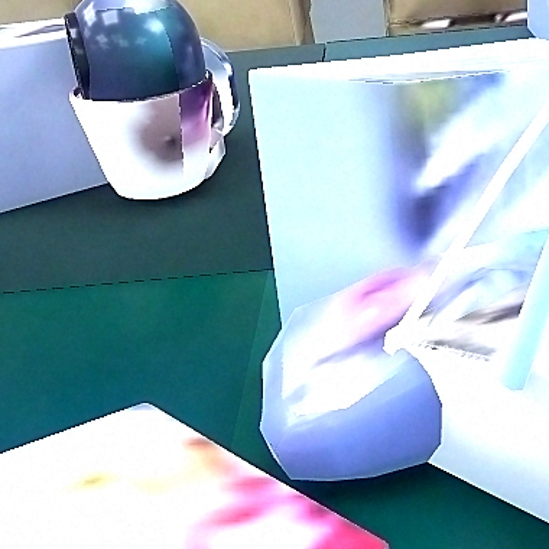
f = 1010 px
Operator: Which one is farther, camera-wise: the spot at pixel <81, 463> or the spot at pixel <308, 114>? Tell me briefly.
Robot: The spot at pixel <308, 114> is farther.
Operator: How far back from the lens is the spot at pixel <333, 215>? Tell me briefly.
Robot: About 448mm from the camera.
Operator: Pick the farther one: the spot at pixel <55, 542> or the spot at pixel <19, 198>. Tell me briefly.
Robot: I'd go with the spot at pixel <19, 198>.
